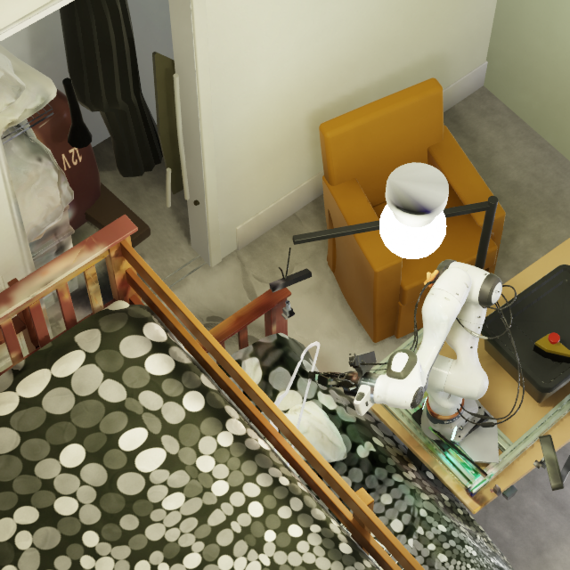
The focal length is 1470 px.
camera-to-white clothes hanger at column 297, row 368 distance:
443 cm
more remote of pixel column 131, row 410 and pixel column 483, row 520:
Pixel column 483, row 520
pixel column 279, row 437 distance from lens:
407 cm
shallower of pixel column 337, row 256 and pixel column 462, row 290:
Pixel column 462, row 290
